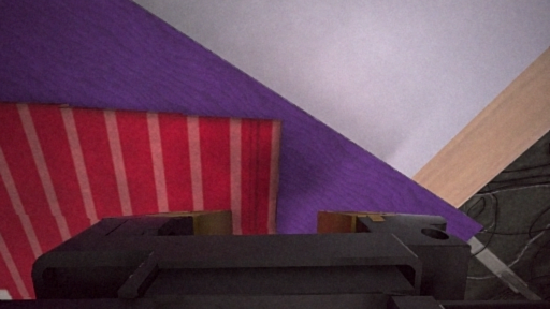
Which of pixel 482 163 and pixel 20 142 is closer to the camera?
pixel 20 142

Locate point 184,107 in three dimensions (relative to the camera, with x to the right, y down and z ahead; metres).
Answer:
(-0.056, -0.029, 0.136)

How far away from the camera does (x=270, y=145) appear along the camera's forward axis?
0.14 m

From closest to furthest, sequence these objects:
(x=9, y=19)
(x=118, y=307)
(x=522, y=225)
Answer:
(x=118, y=307), (x=9, y=19), (x=522, y=225)

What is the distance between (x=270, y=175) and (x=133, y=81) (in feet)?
0.33

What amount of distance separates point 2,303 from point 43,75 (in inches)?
6.19

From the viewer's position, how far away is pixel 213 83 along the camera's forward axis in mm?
131

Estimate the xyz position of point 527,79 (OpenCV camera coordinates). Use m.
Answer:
(0.289, -0.085, 0.252)

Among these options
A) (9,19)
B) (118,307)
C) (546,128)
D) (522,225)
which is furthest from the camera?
(522,225)

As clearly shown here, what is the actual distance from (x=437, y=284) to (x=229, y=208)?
12.3 centimetres

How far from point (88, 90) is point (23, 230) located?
4.77 inches

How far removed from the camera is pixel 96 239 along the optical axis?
44 mm

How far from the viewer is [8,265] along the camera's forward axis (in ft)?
0.56

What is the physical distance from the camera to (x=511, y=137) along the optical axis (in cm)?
27.4

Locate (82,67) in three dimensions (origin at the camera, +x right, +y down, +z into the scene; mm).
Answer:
(-113, -51, 130)

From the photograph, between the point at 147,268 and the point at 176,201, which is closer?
the point at 147,268

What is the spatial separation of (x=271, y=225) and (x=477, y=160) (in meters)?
0.29

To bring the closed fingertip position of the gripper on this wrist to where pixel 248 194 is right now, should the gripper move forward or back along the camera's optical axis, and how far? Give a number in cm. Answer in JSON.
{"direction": "forward", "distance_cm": 2.2}

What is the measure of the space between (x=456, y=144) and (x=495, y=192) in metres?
1.00

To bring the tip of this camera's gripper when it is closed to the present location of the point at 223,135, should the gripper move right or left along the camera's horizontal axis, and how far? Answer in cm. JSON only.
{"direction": "left", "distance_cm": 3.2}

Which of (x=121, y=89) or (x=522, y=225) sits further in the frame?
(x=522, y=225)

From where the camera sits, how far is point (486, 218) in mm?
1018

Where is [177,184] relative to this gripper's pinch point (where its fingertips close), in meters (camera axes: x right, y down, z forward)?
(-0.065, -0.020, 0.020)

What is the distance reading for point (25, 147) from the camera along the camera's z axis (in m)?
0.14

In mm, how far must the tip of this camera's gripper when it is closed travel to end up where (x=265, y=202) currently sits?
26

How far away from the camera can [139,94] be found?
0.440 ft

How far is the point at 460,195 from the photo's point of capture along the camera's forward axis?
300 millimetres
